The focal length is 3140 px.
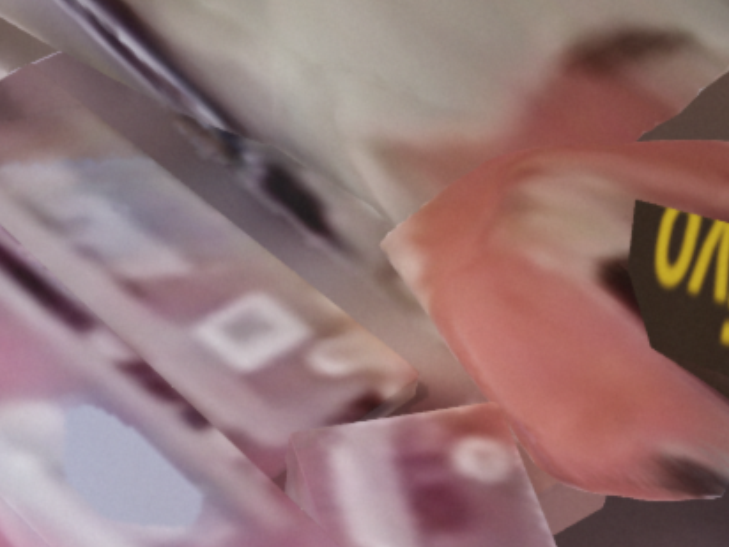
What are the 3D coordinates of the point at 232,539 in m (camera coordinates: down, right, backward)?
(0.028, -0.014, -0.336)

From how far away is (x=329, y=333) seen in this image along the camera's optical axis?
367 millimetres

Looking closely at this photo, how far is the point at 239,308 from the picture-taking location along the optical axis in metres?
0.368

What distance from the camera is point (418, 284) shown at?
1.219 ft

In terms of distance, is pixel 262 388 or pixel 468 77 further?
pixel 468 77

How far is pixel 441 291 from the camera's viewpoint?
1.202ft

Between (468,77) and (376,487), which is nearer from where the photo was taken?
(376,487)

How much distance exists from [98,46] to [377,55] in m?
0.036

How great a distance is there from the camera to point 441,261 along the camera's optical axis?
1.222ft

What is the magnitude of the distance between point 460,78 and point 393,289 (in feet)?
0.093

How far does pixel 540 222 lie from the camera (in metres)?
0.372

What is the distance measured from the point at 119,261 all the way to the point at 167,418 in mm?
30

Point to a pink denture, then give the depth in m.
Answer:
(561, 390), 0.362 m

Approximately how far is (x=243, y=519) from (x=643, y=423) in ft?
0.164

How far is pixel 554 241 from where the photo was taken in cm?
37.0

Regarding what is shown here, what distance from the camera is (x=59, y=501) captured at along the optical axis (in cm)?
33.7

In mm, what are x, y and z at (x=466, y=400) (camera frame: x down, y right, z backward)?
(15, 12, -367)
